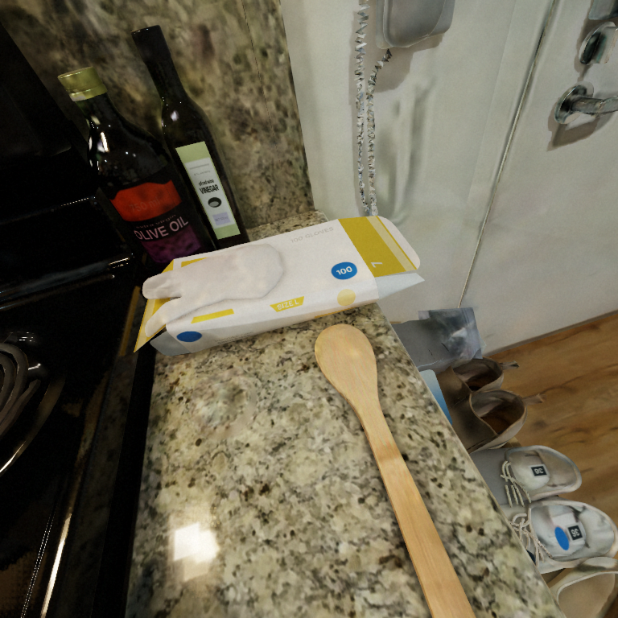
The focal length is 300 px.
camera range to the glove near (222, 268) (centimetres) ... 34.1
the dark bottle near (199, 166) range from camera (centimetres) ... 36.9
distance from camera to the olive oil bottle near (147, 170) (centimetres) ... 32.8
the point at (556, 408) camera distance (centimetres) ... 102.5
